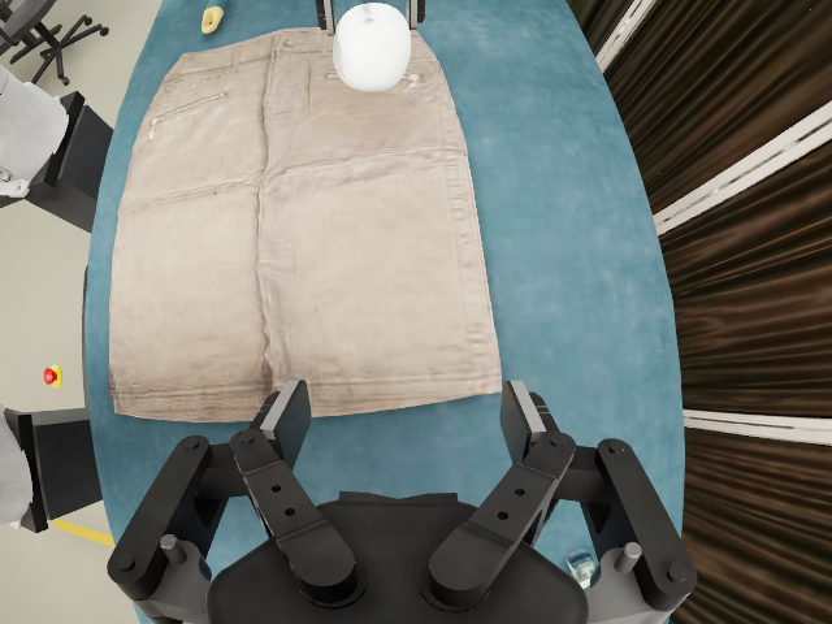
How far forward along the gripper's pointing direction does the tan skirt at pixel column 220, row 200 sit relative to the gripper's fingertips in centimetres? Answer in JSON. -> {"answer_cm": 24.4}
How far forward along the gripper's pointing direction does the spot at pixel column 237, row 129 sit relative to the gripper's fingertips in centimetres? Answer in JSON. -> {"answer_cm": 28.9}
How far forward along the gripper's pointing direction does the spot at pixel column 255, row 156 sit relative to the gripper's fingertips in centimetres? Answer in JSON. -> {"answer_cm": 27.0}
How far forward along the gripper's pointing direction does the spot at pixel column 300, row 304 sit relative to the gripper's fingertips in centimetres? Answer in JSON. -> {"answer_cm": 20.0}
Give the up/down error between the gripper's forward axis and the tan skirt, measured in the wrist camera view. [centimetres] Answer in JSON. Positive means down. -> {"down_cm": -7.7}
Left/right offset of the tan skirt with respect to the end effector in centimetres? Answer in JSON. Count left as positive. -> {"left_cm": 20.6}
